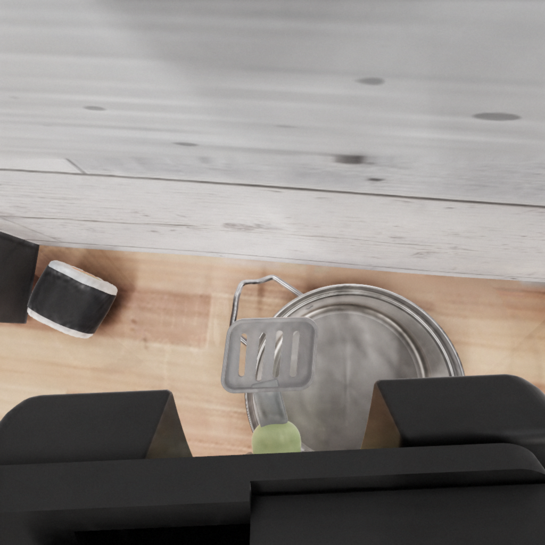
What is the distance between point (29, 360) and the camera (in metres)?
0.224

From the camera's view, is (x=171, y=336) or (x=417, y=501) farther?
(x=171, y=336)

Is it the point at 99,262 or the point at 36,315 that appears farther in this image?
the point at 99,262

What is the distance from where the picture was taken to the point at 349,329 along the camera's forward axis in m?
0.214

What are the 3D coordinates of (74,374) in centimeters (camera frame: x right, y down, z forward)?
(-10.6, 5.5, 22.1)

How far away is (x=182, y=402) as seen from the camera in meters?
0.215

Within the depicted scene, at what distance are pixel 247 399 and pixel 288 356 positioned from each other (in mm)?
53

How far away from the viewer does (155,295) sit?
8.85 inches

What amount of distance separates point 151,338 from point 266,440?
4.16 inches

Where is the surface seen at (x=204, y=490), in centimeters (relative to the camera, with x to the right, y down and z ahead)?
(-0.6, 2.0, 3.7)

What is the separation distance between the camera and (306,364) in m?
0.143

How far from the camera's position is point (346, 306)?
0.215 meters

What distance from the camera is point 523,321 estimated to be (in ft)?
0.693

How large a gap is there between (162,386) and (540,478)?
201 millimetres

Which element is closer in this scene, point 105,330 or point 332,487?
point 332,487

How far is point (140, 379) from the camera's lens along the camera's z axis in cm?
21.9

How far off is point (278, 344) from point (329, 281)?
0.043m
